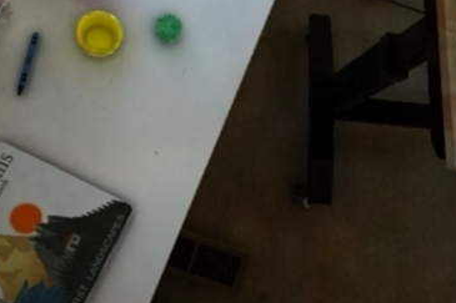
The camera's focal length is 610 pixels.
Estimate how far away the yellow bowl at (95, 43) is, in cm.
77.9
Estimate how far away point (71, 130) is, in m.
0.775
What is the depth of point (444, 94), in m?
1.176
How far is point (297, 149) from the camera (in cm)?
201.2
